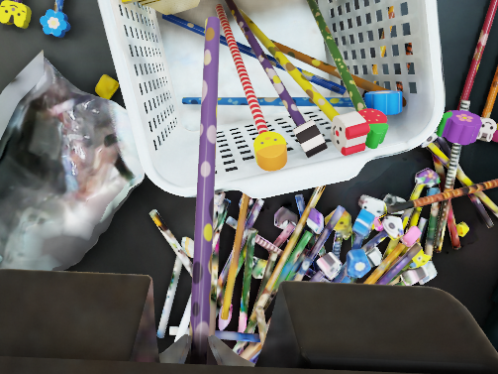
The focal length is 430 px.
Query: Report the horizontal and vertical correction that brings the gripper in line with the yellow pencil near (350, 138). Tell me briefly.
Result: The move is 87 mm right and 18 mm up.
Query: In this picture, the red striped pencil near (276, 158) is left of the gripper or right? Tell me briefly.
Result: That's right.
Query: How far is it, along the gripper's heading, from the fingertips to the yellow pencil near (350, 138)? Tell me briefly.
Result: Approx. 129 mm.
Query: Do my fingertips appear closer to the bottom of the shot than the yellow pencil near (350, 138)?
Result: Yes.
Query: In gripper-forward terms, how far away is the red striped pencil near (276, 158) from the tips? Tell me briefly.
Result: Approximately 125 mm.
